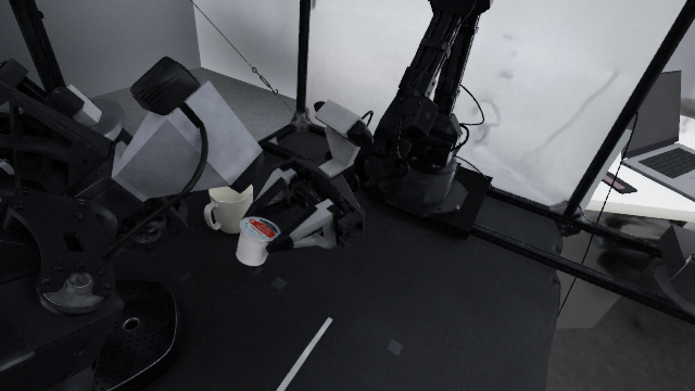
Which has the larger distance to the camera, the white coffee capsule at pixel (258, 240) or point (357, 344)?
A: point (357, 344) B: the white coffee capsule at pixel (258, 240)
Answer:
A
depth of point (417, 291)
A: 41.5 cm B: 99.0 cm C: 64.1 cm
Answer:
C
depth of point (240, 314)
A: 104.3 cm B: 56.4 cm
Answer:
B
